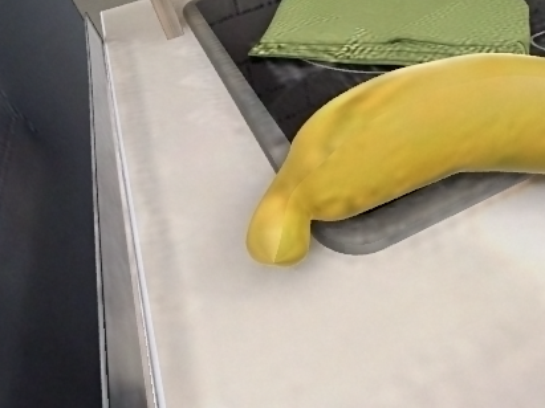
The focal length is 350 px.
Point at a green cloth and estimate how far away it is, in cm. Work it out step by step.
Pixel: (340, 28)
Opposite edges: (274, 16), (527, 5)
Span in the image = sqrt((527 - 274)^2 + (16 - 5)^2) = 253 px
Actual span ≈ 10.5 cm
Distance = focal length * actual span / span in the image = 350 * 10.5 / 253 = 14.5 cm
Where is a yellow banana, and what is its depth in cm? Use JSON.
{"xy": [391, 111], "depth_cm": 7.2}
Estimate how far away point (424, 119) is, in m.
0.07
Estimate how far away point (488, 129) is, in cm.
7.7
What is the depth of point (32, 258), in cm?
24.1
